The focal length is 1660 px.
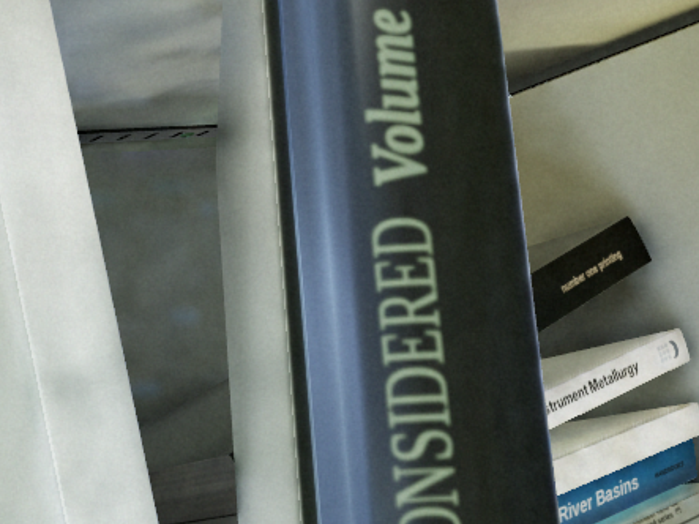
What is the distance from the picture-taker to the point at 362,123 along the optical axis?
162 mm

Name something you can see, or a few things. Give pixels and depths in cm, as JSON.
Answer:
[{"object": "white paperback", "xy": [579, 439], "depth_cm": 68.9}, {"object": "white book", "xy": [647, 359], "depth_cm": 69.1}]

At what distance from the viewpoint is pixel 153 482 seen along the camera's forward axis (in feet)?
1.97

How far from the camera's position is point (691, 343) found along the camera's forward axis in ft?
2.33

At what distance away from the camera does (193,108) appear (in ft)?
2.27

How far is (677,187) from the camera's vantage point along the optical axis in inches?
27.88

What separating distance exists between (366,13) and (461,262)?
0.089 ft

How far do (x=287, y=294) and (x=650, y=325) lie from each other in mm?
582

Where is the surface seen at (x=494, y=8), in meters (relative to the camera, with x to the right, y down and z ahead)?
(0.015, -0.026, 0.171)

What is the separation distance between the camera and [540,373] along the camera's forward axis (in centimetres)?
15.9

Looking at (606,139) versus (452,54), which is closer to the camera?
(452,54)

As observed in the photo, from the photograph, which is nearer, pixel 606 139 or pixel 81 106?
pixel 81 106

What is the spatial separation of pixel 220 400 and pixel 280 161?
1.794 ft

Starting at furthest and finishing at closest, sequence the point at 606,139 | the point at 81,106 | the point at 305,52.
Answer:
the point at 606,139 > the point at 81,106 > the point at 305,52

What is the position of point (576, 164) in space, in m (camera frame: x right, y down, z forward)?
(0.101, -0.043, 0.747)

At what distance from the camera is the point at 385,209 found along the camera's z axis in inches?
6.27

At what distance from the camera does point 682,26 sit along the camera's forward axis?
0.73 m
